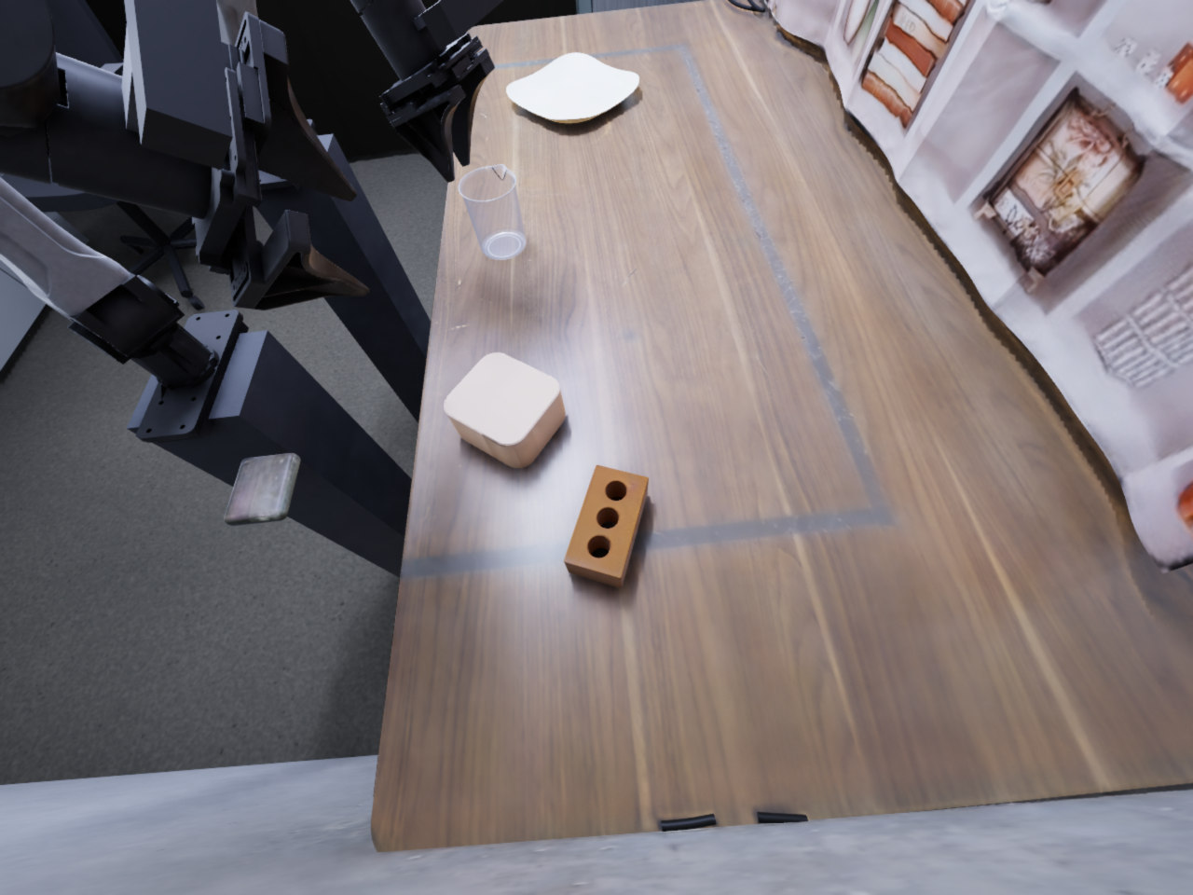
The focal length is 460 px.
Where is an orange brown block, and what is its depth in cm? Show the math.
Location: (610, 538)
Edge pixels: (591, 578), (622, 470)
Apparent size = sqrt((622 - 591)^2 + (578 - 470)^2) = 112 px
Real size ≈ 10.6 cm
Depth = focal length * real size / apparent size = 460 * 10.6 / 112 = 43.5 cm
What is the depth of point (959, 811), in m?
0.338
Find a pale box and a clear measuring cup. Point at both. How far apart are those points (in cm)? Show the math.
Pale box: at (508, 428), depth ≈ 46.9 cm
Clear measuring cup: at (493, 193), depth ≈ 64.9 cm
Difference across the image ≈ 34.1 cm
Depth difference = 64.9 - 46.9 = 18.0 cm
Distance = sqrt(difference across the image^2 + depth difference^2) = sqrt(34.1^2 + 18.0^2) = 38.6 cm
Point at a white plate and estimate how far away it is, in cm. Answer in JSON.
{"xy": [571, 97], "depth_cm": 88.1}
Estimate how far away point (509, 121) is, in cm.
85.6
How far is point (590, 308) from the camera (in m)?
0.615
